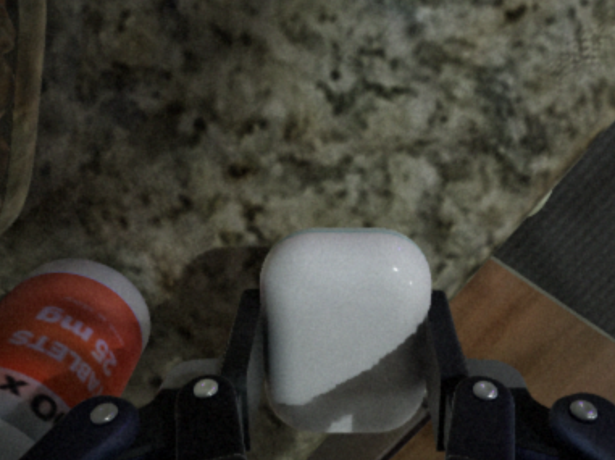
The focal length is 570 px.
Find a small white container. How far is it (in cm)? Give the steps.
Location: (339, 344)
Opposite edges: (345, 227), (345, 432)
Span in the image = 432 - 227 = 205 px
True span ~ 5.6 cm
Depth = focal length * true span / span in the image = 570 * 5.6 / 205 = 15.6 cm
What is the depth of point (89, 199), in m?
0.201
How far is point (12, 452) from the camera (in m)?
0.136
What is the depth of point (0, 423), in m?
0.139
